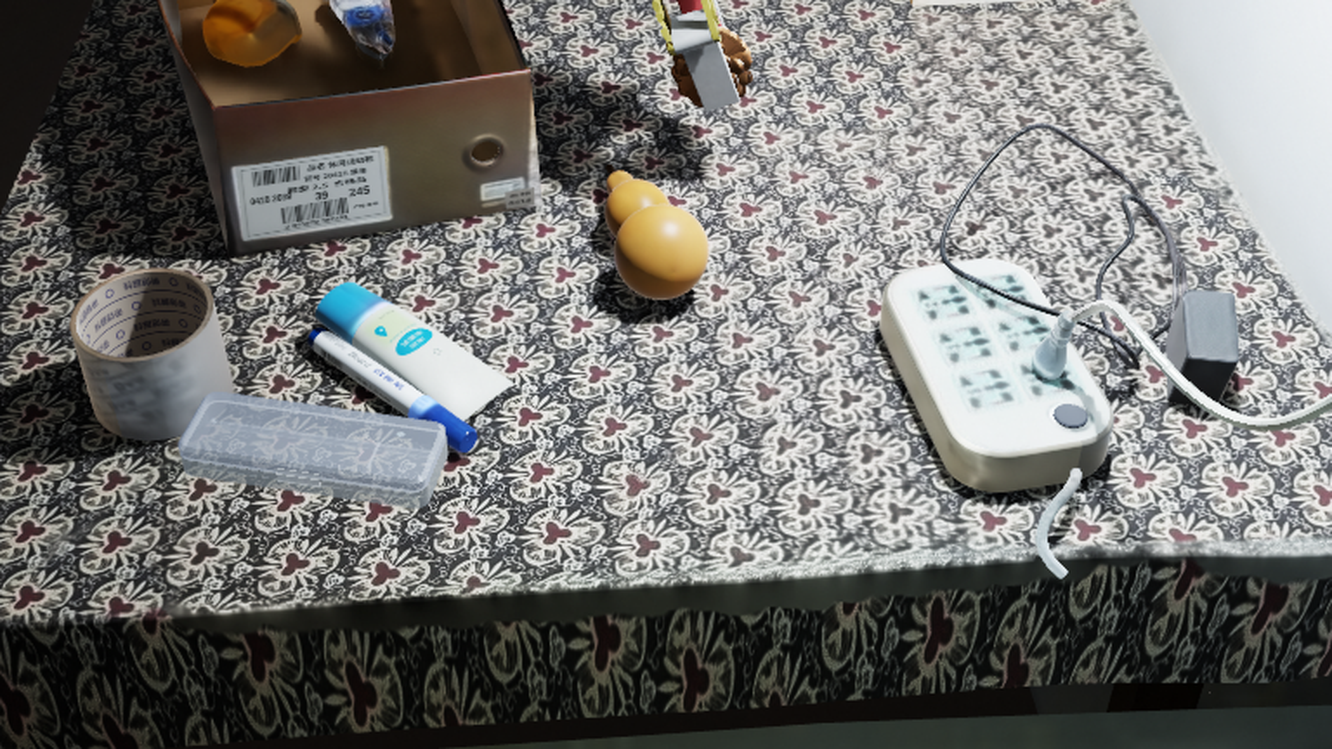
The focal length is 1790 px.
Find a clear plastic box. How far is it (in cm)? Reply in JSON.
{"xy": [316, 441], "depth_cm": 97.4}
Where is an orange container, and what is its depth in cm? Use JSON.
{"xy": [259, 40], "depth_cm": 126.8}
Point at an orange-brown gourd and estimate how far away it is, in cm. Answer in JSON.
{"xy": [642, 255], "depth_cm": 106.3}
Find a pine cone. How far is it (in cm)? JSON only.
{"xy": [741, 73], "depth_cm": 113.9}
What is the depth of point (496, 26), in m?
1.180
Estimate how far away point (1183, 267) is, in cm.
110.7
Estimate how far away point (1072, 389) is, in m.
0.998
